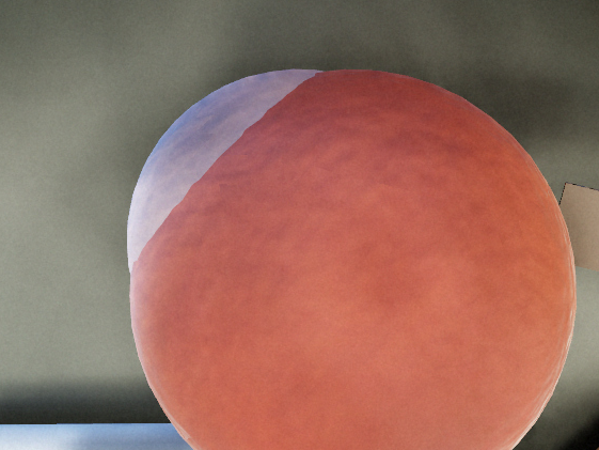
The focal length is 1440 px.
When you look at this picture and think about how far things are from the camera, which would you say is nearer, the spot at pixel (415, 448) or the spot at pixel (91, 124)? the spot at pixel (415, 448)
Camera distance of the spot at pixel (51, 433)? around 282 mm
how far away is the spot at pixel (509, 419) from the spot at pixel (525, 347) around 12 mm
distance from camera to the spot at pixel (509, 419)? around 219 mm
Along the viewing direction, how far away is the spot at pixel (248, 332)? around 209 mm
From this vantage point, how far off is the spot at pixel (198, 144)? around 224 mm
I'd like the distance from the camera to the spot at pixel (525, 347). around 215 mm
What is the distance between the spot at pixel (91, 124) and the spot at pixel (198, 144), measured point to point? around 55 mm
